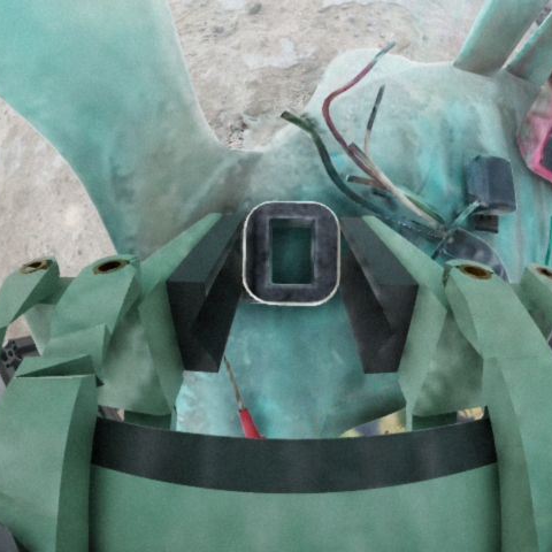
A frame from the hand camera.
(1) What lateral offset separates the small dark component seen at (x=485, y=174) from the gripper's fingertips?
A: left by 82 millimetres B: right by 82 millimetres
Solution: B
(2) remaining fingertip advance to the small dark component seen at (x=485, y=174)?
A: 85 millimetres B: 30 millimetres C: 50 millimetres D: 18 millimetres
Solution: D
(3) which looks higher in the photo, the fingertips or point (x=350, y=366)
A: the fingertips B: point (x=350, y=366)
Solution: A
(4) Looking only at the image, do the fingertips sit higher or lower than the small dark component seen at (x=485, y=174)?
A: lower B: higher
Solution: A
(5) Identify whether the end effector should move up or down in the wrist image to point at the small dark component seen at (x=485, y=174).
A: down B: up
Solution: B
